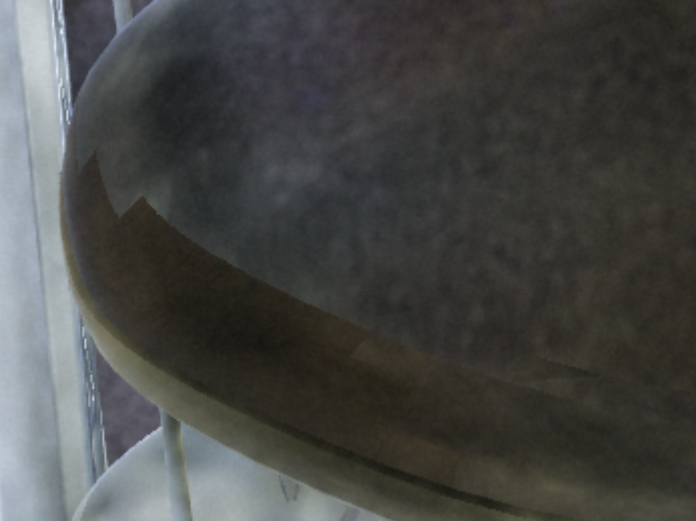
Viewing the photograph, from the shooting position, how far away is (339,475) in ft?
0.821

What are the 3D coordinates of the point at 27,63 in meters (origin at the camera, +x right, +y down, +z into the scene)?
(-0.179, -0.110, 1.024)

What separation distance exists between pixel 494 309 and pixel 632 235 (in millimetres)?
19

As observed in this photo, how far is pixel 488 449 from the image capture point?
234 millimetres

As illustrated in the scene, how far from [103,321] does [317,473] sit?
0.037 metres

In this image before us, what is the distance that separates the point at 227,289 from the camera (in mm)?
239

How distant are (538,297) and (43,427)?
0.661m

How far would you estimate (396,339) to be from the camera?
230 millimetres

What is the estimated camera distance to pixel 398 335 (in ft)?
0.753

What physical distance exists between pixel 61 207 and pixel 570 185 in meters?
0.085

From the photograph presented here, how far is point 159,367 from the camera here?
256 millimetres

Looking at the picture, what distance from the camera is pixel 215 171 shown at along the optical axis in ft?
0.776

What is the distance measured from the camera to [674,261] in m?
0.218

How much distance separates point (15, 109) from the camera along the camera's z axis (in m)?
0.975

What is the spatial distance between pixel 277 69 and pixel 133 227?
1.15 inches

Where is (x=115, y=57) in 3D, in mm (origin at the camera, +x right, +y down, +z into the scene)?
(-33, -29, 258)

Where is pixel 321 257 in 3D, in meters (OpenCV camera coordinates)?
(-0.003, 0.000, 0.231)

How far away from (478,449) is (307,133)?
0.149 ft
